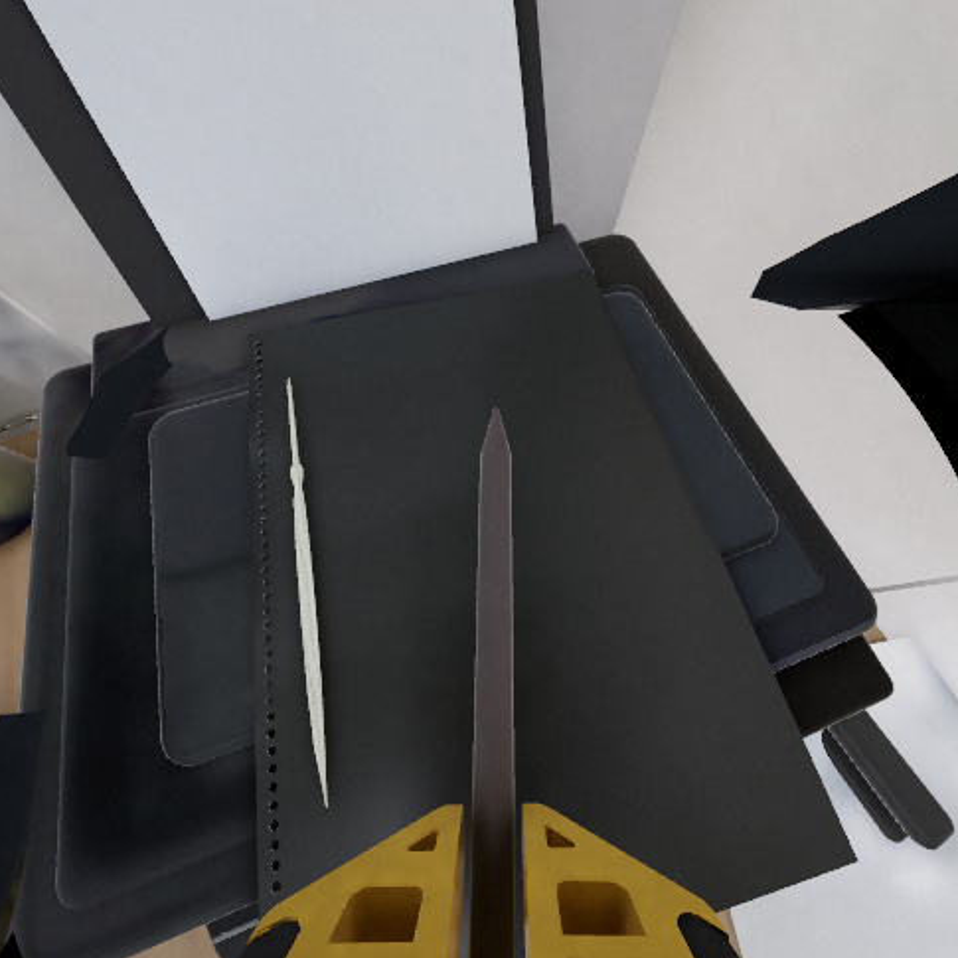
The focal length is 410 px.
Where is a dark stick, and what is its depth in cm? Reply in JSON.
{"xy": [500, 911], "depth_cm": 7.2}
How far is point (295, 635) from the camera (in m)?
0.176
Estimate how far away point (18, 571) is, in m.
0.324
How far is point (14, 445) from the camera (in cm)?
36.6
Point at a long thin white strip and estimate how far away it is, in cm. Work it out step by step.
Pixel: (305, 601)
Opposite edges: (288, 379), (323, 801)
Size in the image = √((323 − 288)² + (801 − 379)²) = 423 px
Physical size ≈ 19.0 cm
Distance from the camera = focal length × physical size ÷ size in the image = 410 × 19.0 ÷ 423 = 18.4 cm
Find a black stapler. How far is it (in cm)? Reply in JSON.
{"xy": [864, 753], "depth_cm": 25.7}
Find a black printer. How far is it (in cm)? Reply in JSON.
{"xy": [170, 512], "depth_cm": 19.8}
